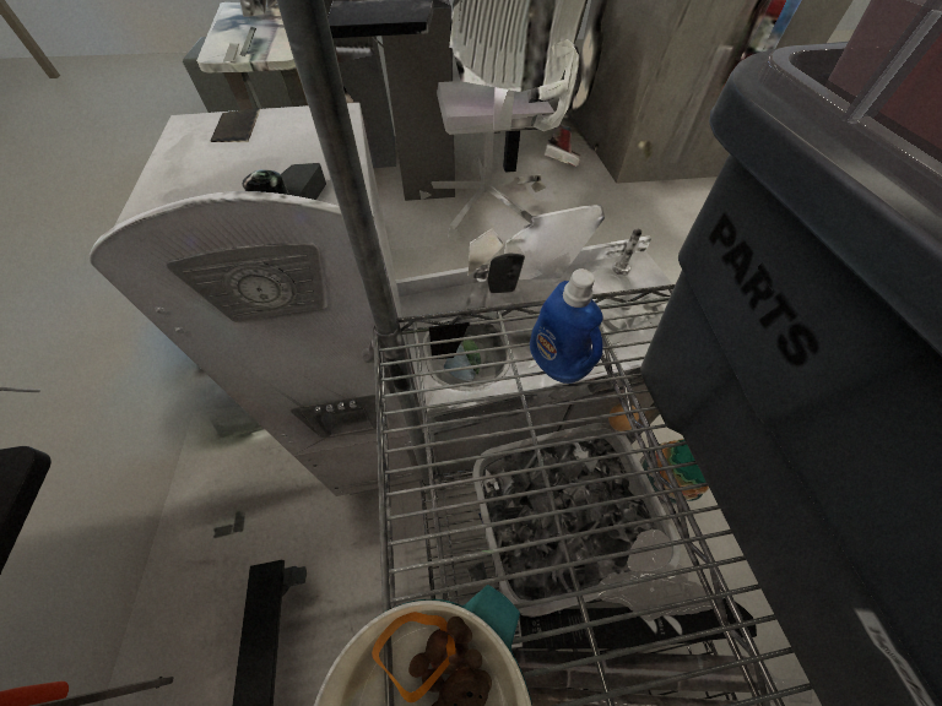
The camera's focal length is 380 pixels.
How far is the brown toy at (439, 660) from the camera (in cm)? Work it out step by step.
Physical span ≈ 7.1 cm
Edge pixels: (371, 652), (481, 665)
Span in pixels = √((481 − 371)² + (665 − 652)²) = 111 px
Depth = focal length × physical span ÷ span in pixels = 380 × 7.1 ÷ 111 = 24.3 cm
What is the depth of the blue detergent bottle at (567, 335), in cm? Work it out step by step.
Physical span ≈ 7.0 cm
Edge pixels: (539, 313), (599, 360)
Span in pixels = √((599 − 539)² + (360 − 313)²) = 76 px
Depth = focal length × physical span ÷ span in pixels = 380 × 7.0 ÷ 76 = 35.0 cm
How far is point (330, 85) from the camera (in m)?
0.23
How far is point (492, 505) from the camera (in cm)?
78.6
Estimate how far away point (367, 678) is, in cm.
26.0
